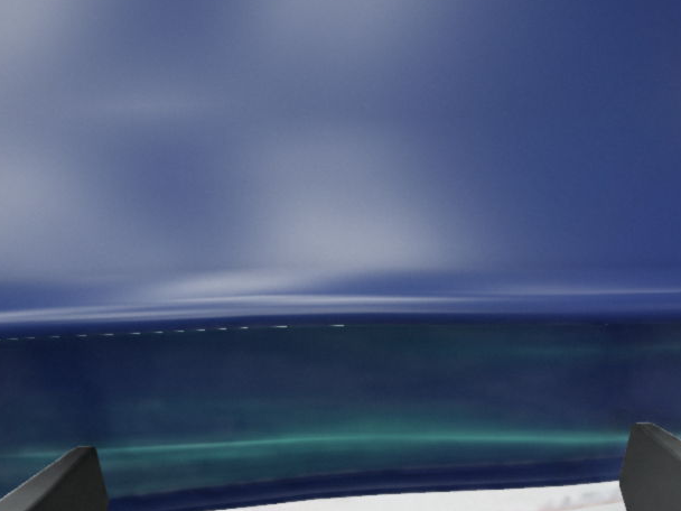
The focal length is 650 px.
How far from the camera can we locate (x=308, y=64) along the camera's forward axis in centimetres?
9.0

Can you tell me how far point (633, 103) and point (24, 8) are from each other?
3.38 inches

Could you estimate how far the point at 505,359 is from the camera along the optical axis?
4.01 inches

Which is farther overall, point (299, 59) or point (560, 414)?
point (560, 414)

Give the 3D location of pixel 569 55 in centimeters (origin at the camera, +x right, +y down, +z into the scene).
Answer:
(3.2, -2.8, 9.2)

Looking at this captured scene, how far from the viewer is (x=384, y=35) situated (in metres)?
0.091

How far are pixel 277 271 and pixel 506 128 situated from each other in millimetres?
37

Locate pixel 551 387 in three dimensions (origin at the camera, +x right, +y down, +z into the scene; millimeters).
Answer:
(35, 22, 110)

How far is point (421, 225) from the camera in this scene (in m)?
0.088

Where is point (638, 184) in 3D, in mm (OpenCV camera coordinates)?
(41, -10, 90)

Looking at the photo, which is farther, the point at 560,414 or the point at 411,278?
the point at 560,414

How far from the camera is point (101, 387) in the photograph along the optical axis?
98mm

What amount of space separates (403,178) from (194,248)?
29mm

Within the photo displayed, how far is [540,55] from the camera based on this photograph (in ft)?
0.301

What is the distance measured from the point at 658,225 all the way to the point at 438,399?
44 mm

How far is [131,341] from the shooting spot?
9.0cm

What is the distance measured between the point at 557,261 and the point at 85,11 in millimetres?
73

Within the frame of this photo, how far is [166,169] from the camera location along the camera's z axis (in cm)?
8.7

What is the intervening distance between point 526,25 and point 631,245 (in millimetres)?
34

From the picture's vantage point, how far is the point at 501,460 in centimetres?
14.8
